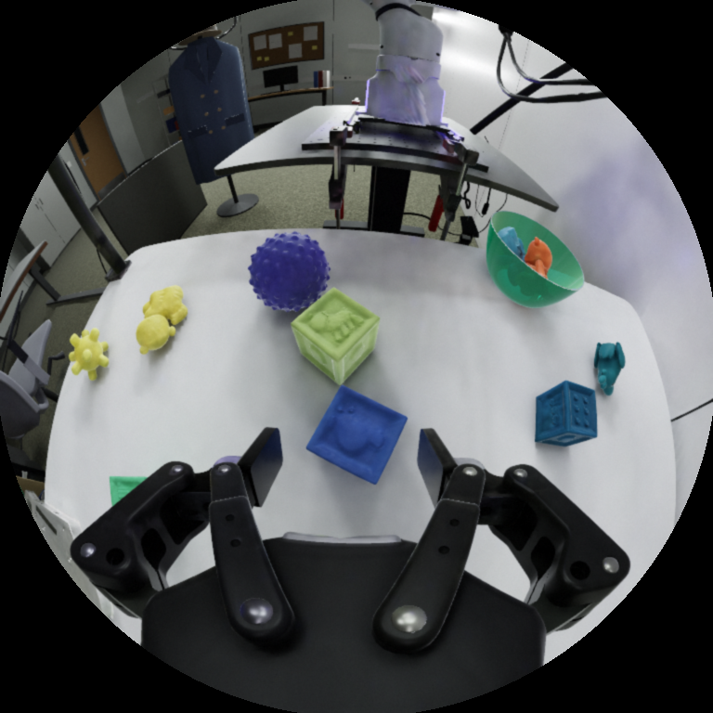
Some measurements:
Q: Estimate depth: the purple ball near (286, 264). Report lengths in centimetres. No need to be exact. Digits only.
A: 20
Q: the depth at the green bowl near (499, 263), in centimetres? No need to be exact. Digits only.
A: 25
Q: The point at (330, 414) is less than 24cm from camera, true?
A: yes
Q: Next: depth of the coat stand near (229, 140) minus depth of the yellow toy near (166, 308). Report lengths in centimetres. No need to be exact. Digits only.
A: 73
